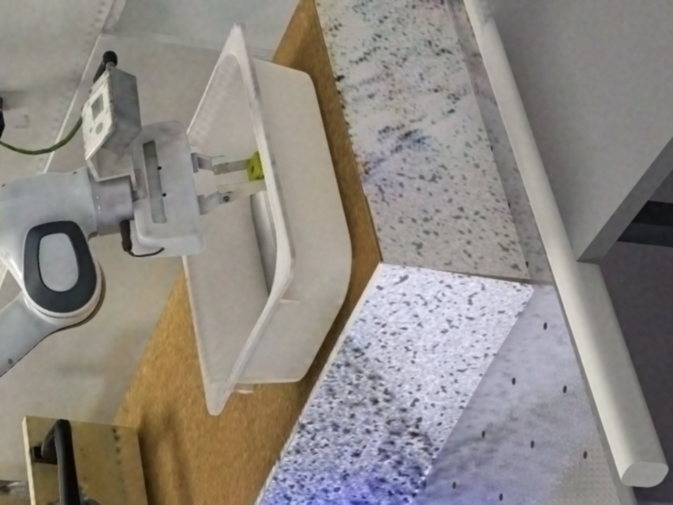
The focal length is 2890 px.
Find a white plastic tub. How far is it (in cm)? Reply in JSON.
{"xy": [244, 325], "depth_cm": 359.7}
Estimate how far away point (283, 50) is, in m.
3.69
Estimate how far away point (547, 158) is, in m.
3.38
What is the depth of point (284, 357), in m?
3.45
